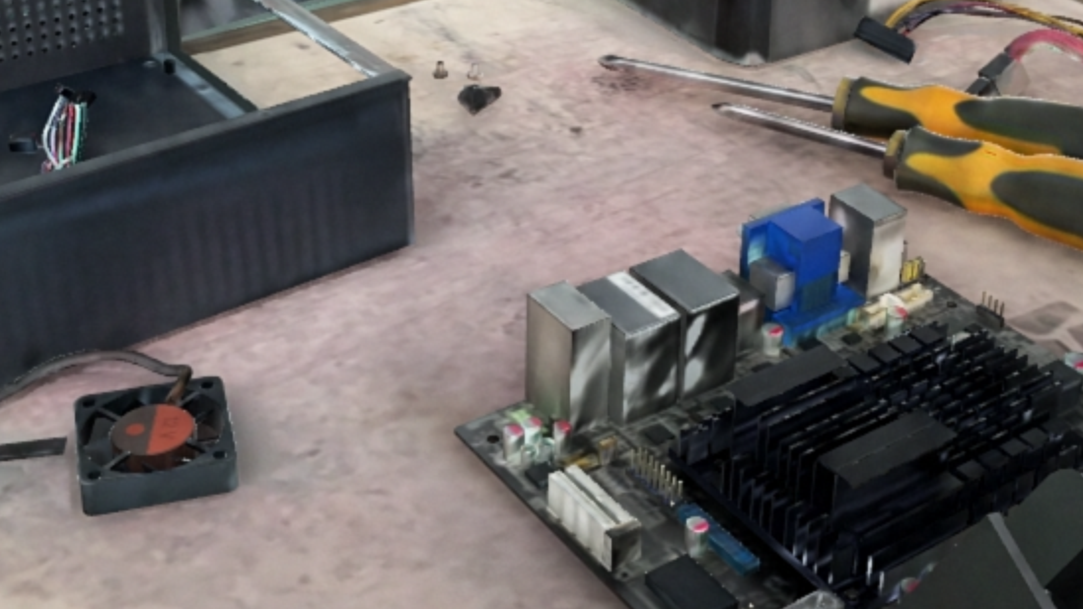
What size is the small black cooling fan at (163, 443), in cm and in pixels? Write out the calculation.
Real size ~ 4.0 cm
Opposite edges: (77, 457), (232, 433)
Size in the image = sqrt((232 - 77)**2 + (457 - 433)**2) = 157 px
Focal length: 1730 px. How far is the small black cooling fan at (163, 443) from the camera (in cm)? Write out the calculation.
Depth = focal length * real size / size in the image = 1730 * 4.0 / 157 = 44.1 cm
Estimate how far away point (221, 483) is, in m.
0.459
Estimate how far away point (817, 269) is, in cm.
52.7
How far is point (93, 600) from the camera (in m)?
0.424
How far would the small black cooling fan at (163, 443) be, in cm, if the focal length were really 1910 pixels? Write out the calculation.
Depth = focal length * real size / size in the image = 1910 * 4.0 / 157 = 48.7 cm
